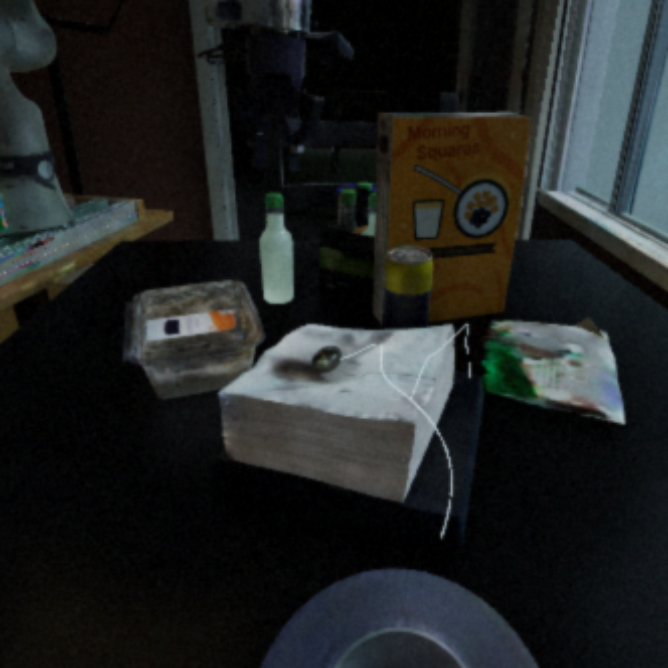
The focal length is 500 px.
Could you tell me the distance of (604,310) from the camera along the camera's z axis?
0.753 meters

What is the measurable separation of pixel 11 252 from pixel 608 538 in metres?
0.978

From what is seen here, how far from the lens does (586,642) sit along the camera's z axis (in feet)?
1.135

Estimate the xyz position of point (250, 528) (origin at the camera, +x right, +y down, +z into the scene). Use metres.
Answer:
(-0.064, 0.151, 0.434)

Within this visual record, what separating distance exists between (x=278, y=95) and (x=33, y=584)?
55.8 cm

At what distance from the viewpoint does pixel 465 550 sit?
1.338ft

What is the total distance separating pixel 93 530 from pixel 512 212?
0.587 meters

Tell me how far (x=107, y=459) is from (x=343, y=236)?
1.389 ft

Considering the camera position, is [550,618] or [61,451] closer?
[550,618]

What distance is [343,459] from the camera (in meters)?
0.412

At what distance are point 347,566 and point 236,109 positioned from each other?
1.901ft

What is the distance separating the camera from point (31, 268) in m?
0.960

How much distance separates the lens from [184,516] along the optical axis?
0.447 metres

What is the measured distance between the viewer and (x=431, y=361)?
1.537ft

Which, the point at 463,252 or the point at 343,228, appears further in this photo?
the point at 343,228

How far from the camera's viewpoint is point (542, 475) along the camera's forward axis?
47.0cm

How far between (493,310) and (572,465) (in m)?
0.312

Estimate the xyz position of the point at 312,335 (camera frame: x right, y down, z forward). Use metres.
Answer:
(-0.019, -0.002, 0.533)

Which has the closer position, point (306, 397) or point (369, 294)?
point (306, 397)

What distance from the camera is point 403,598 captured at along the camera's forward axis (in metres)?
0.322

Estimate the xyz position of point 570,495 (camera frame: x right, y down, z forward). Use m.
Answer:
(0.210, 0.139, 0.449)

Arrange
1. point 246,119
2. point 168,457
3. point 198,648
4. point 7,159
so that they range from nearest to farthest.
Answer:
point 198,648
point 168,457
point 246,119
point 7,159

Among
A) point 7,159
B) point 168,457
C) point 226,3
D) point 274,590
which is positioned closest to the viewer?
point 274,590
